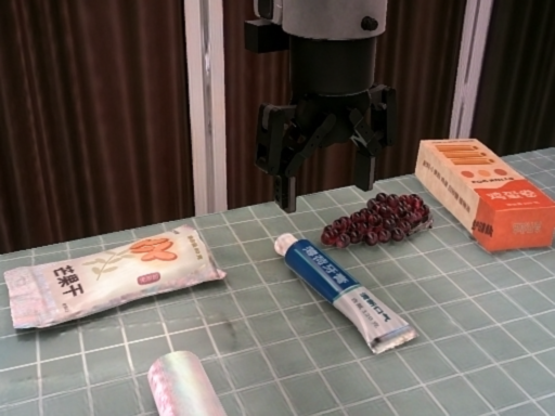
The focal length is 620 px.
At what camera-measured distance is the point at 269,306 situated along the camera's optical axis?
2.070 ft

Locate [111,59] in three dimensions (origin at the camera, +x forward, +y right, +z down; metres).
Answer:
(0.860, -0.230, -0.206)

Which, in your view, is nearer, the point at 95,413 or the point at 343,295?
the point at 95,413

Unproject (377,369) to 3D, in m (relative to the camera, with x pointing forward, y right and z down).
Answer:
(0.550, 0.089, 0.143)

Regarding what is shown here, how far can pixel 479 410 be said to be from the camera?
50.9 centimetres

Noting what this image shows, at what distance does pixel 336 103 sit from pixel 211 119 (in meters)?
0.40

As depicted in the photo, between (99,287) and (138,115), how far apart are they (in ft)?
1.18

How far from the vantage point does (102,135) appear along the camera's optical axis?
910 millimetres

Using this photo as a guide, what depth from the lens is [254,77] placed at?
94.7 centimetres

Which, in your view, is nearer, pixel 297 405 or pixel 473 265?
pixel 297 405

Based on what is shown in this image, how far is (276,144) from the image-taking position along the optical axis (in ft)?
1.77

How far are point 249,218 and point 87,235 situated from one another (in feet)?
1.06

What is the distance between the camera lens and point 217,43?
87.6 cm

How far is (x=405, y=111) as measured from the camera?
1.20m

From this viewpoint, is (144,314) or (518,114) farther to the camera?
(518,114)

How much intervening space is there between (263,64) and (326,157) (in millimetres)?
236

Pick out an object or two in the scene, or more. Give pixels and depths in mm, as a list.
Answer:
- white snack bag (85, 294): 611 mm
- biscuit box (462, 184): 777 mm

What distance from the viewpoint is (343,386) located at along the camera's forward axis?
531 mm
